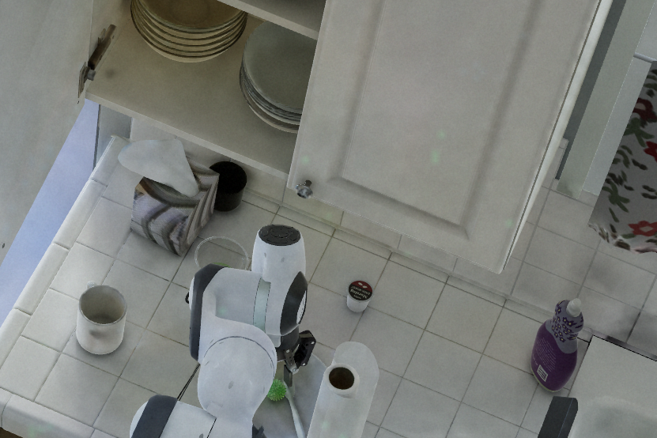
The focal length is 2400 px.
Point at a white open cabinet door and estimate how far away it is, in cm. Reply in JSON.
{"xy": [45, 30], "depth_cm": 344.2}
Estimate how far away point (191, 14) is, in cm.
389.7
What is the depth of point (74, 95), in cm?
379.3
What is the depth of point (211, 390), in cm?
351.6
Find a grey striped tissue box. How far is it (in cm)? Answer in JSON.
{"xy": [179, 228], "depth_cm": 425.8}
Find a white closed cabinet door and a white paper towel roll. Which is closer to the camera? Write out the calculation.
White closed cabinet door: pixel (411, 57), depth ~ 347.3 cm
White paper towel roll: pixel (360, 379), depth ~ 401.6 cm
Compare the depths: 347.3 < 401.6
Answer: white closed cabinet door
